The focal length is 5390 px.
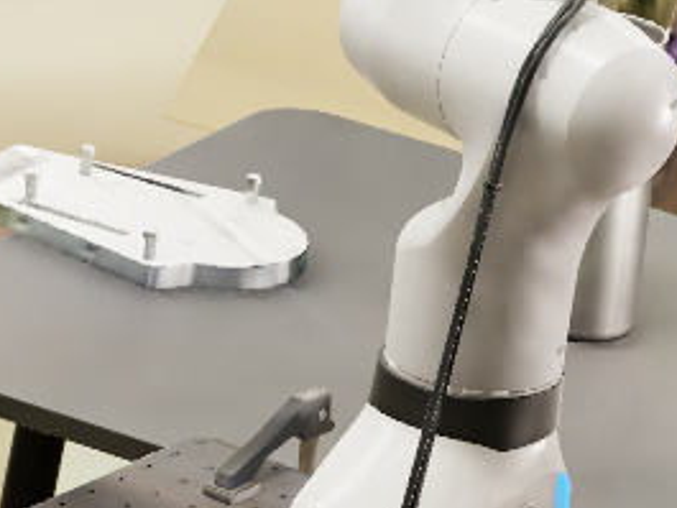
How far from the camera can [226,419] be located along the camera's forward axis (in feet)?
12.478

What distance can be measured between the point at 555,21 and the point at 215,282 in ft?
2.977

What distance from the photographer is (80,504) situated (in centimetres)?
354.7

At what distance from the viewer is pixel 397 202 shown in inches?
167.25

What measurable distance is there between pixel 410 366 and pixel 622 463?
55.8 cm

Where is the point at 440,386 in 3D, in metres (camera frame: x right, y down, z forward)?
(0.060, 0.078, 3.177)

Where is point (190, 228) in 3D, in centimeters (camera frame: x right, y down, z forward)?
(-11.2, -1.9, 408.7)

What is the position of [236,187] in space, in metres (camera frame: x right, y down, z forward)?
(-0.080, -0.052, 4.241)

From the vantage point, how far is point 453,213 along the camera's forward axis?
126.90 inches

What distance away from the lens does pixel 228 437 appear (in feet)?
12.382

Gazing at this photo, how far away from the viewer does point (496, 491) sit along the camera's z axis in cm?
327.1

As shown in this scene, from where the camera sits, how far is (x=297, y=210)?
420.8 cm

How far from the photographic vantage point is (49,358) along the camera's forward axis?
387.3cm

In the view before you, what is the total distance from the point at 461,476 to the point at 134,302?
770mm

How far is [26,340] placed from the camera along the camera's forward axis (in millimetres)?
3899
